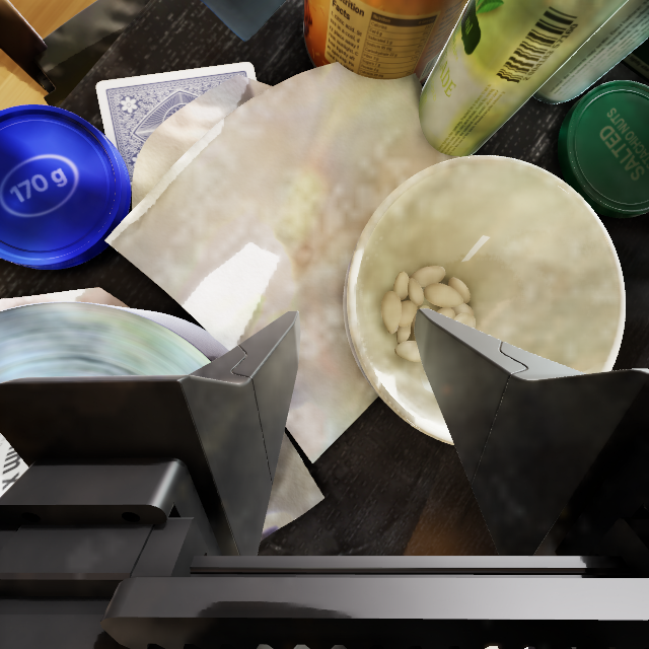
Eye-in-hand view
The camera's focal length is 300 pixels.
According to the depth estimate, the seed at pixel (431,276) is 17 cm from the camera.
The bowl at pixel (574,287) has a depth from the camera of 14 cm.
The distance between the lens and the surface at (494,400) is 7 cm.
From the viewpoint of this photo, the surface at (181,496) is 4 cm away.
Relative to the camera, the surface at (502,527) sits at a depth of 7 cm.
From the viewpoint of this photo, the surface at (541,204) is 13 cm away.
